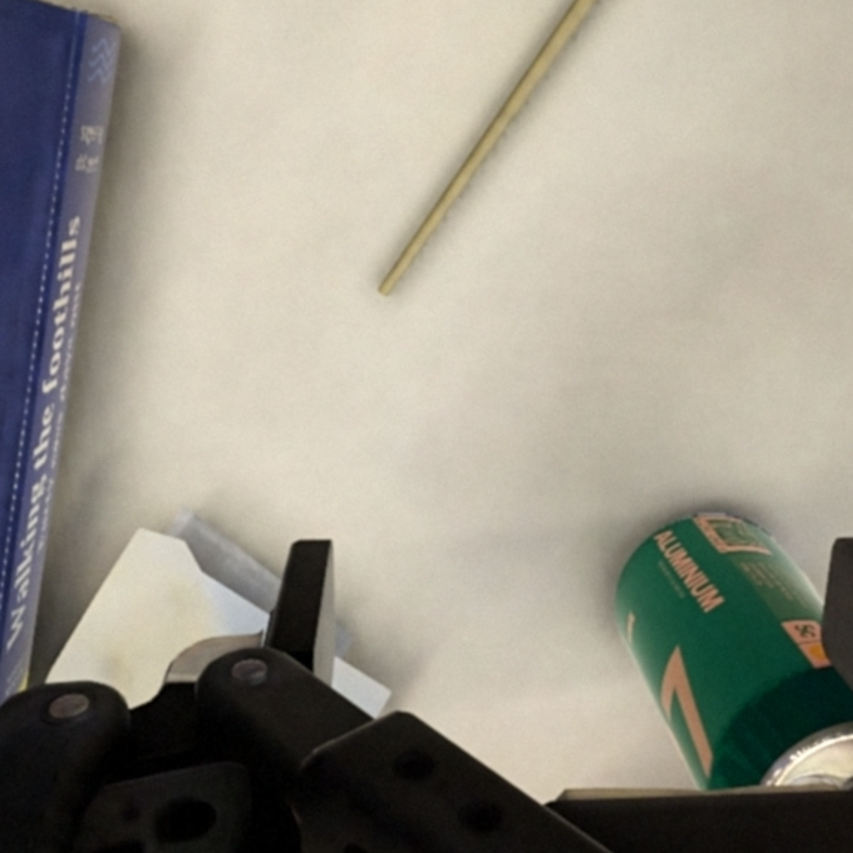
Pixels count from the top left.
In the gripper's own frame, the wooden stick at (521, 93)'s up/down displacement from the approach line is 8.4 cm up.
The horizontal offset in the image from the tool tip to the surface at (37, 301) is 12.9 cm to the left.
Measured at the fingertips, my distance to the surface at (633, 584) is 16.0 cm.
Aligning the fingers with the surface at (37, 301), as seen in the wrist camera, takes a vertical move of 2.8 cm up.
